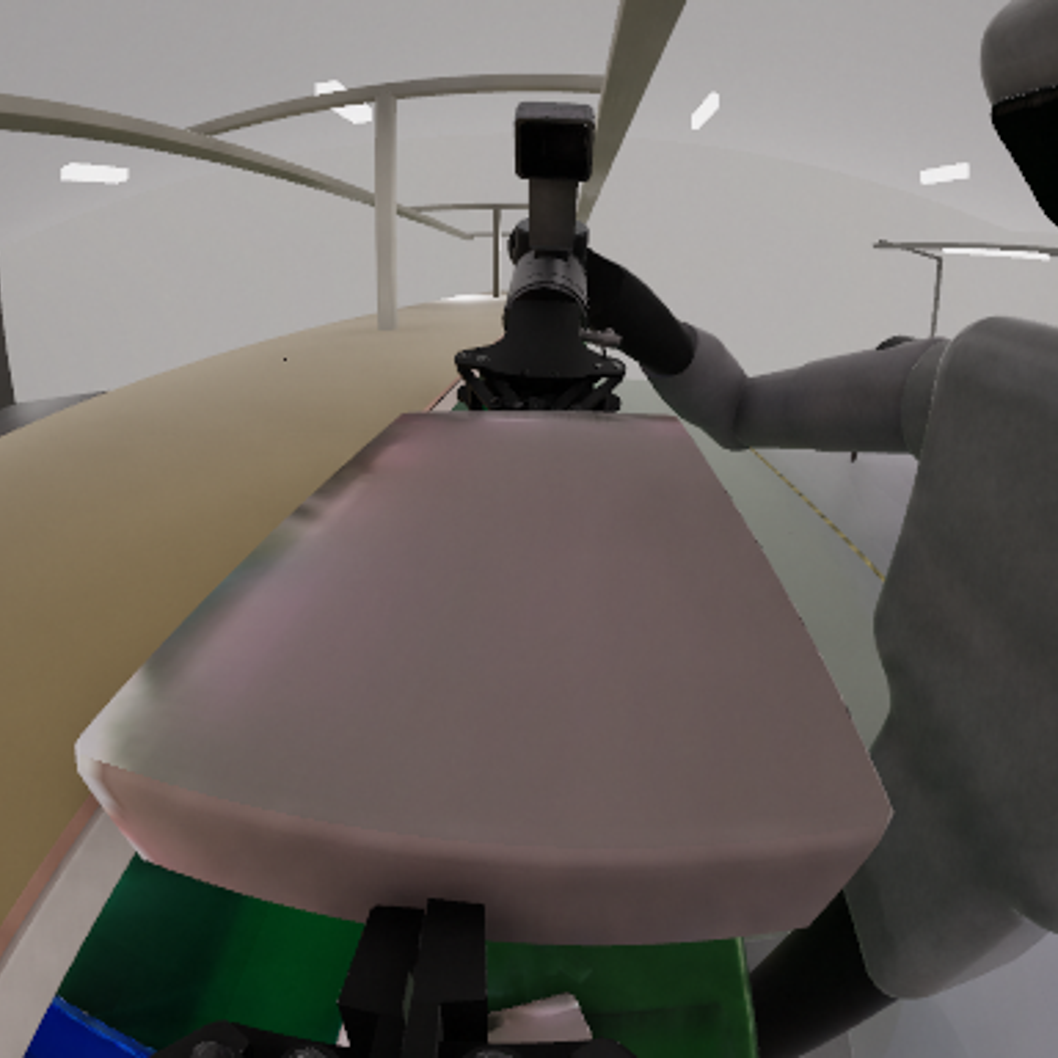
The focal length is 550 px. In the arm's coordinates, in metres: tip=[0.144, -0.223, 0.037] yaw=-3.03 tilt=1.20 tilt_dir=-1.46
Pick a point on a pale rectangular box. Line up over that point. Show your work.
Pale rectangular box: pixel (596, 717)
Going straight down, the gripper lands at: (435, 928)
Gap right in the picture ~ 0.023 m
Gap up in the picture ~ 0.019 m
Picture right, in the arm's axes = (cos(yaw), sin(yaw)) = (cos(-3.03), sin(-3.03)) = (-0.994, -0.111)
Picture up, in the arm's axes = (-sin(yaw), cos(yaw)) = (0.111, -0.994)
Move = gap right * picture right + gap up * picture up = 0.023 * (-0.994, -0.111) + 0.019 * (0.111, -0.994) = (-0.021, -0.021) m
Goal = tip + move = (0.144, -0.223) + (-0.021, -0.021) = (0.123, -0.244) m
Distance to move = sqrt((-0.021)**2 + (-0.021)**2) = 0.030 m
Lined up before the move (within 0.02 m)? 0.030 >= 0.02, so no
